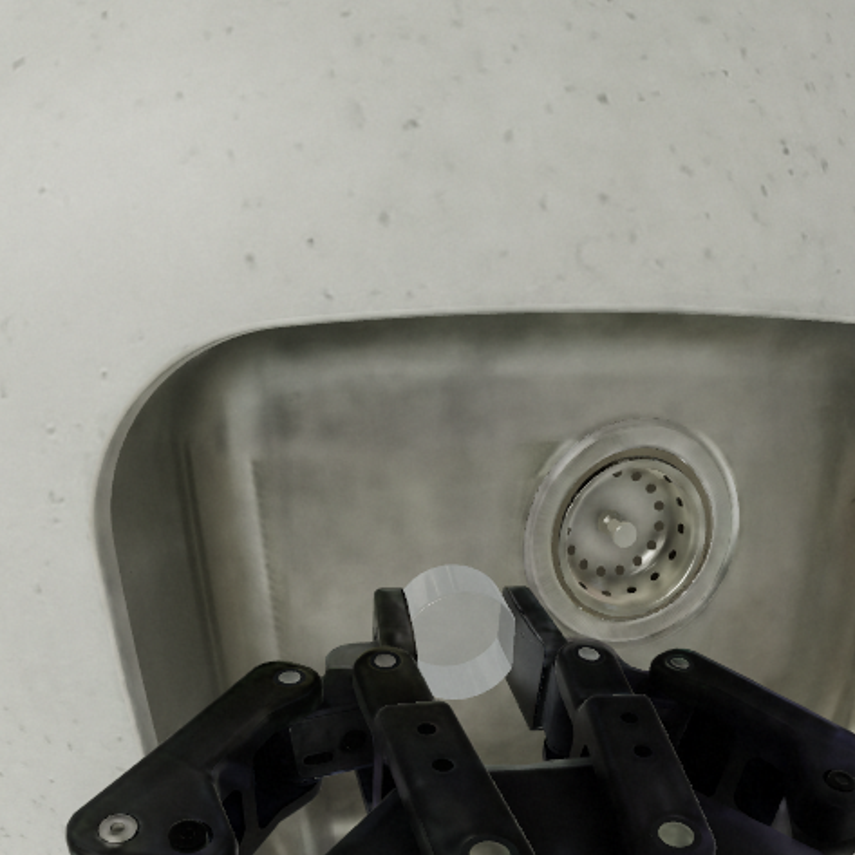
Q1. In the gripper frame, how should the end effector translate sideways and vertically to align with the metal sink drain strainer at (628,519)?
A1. 12.3 centimeters right, 2.1 centimeters down

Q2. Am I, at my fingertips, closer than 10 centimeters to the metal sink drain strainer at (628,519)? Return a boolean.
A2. false

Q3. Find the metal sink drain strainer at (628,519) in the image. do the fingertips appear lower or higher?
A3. lower

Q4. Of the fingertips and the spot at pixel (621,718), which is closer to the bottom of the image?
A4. the spot at pixel (621,718)

